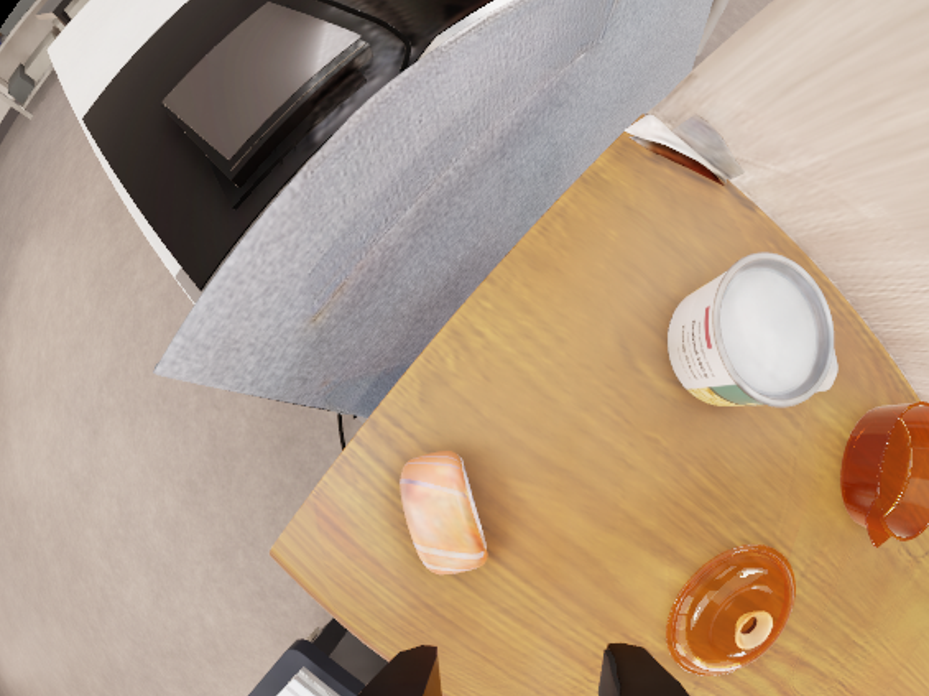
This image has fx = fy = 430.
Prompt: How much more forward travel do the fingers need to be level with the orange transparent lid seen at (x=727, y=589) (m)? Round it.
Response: 0.07

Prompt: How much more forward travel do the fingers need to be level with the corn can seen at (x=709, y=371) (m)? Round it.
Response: 0.06

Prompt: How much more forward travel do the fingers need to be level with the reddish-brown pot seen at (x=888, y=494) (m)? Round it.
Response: 0.09

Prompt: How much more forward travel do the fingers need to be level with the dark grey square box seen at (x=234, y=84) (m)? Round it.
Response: 0.08

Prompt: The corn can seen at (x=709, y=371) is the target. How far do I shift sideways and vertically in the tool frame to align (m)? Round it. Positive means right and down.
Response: [0.08, -0.09]

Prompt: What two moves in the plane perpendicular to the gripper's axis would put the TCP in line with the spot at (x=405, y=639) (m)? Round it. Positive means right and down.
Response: [-0.06, 0.05]

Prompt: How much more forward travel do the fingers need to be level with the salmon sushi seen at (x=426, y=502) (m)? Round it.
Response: 0.06

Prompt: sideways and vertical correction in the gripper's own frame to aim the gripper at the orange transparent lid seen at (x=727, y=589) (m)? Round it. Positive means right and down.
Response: [0.11, 0.02]

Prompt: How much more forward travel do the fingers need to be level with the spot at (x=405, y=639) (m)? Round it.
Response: 0.08

